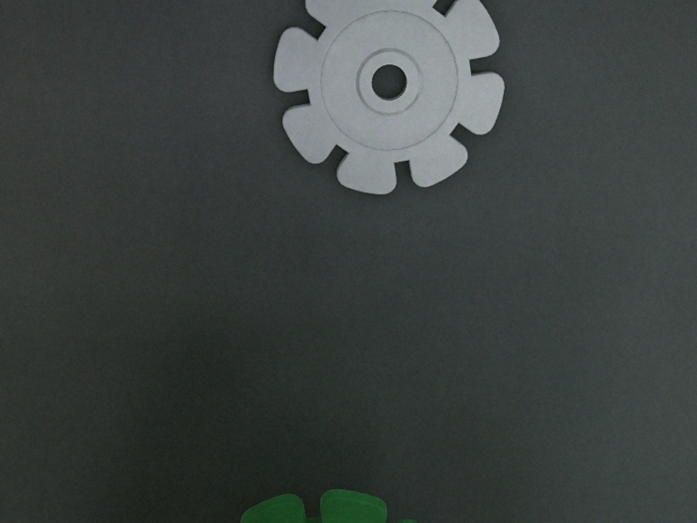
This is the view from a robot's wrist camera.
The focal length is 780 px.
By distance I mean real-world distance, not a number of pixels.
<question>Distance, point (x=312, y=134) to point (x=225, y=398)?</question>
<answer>approximately 5 centimeters</answer>
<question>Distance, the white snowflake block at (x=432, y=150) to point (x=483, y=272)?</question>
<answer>approximately 2 centimeters</answer>
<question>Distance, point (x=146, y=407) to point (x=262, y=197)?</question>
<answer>approximately 4 centimeters</answer>
